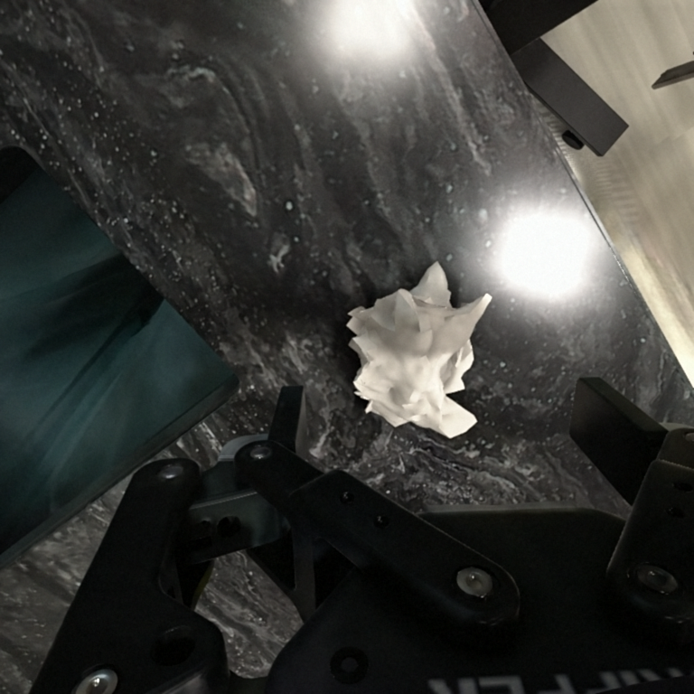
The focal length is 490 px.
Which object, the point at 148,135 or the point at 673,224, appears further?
the point at 673,224

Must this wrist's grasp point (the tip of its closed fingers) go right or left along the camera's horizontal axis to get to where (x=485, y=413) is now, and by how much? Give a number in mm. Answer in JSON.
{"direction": "right", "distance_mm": 42}

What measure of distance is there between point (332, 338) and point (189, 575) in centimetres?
14.1

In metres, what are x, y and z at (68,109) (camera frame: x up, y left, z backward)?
(0.096, 0.113, -0.197)

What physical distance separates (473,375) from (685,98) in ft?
3.605

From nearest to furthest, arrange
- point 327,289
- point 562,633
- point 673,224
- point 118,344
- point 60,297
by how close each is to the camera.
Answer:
point 562,633, point 327,289, point 60,297, point 118,344, point 673,224

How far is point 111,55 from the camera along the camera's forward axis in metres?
0.191

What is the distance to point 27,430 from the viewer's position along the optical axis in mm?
484

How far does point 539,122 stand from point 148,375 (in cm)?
45.0

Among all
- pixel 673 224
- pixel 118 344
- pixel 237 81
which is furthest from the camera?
pixel 673 224

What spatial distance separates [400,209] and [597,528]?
0.515 ft

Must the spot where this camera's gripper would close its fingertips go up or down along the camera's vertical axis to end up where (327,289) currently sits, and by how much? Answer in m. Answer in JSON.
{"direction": "up", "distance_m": 0.042}

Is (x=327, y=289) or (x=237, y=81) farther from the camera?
(x=327, y=289)

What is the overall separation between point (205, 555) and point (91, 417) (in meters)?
0.504

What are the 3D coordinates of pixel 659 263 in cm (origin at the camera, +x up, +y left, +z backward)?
(18.9, -70.6, -109.9)

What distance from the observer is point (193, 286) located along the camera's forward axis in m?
0.222

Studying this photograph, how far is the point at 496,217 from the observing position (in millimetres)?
214

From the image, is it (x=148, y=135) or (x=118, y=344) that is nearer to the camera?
(x=148, y=135)

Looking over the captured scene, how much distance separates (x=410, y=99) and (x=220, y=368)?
12.59 inches

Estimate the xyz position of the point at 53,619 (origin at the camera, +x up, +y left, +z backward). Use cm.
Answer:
(-16.2, 17.5, -29.0)

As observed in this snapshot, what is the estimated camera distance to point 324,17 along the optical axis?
0.188 metres

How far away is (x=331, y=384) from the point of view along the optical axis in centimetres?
24.1

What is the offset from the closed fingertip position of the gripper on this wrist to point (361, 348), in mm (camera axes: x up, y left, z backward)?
(15, 23, -30)

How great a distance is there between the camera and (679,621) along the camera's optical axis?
6.3cm

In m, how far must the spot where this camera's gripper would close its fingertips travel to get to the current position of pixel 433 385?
0.039

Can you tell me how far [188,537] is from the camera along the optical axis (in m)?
0.104

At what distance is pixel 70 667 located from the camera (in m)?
0.062
